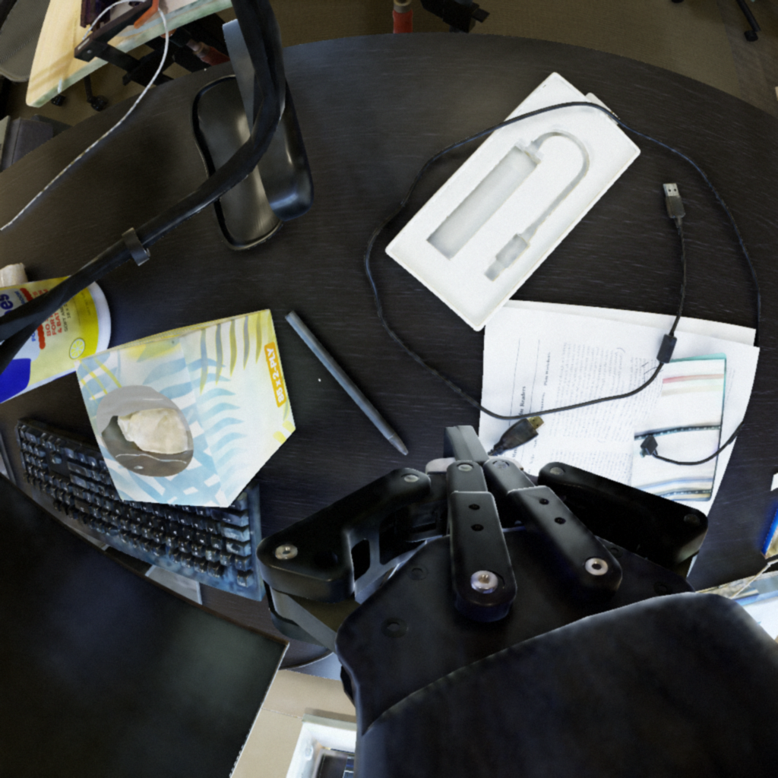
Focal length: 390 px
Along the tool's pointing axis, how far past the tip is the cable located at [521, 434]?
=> about 5.0 inches
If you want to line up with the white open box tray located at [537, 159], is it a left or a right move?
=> right
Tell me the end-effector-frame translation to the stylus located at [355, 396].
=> 2.2 inches left, 0.9 inches down, 6.0 inches forward
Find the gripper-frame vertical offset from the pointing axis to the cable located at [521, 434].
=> 2.0 inches down
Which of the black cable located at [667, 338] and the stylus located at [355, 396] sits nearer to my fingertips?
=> the stylus
